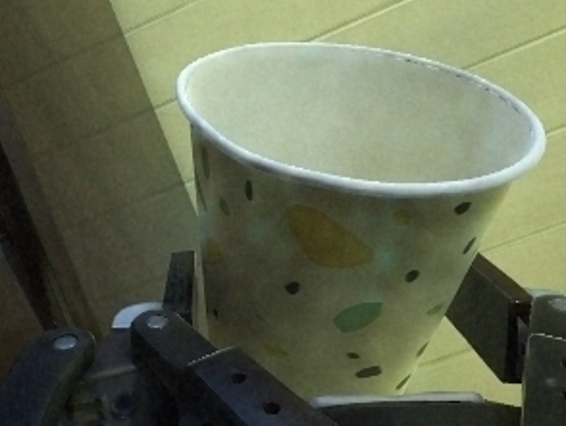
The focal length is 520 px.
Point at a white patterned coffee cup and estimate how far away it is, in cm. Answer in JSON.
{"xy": [314, 201], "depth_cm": 10.0}
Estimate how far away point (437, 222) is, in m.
0.10
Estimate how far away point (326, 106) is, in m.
0.18
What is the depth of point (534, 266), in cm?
49.0
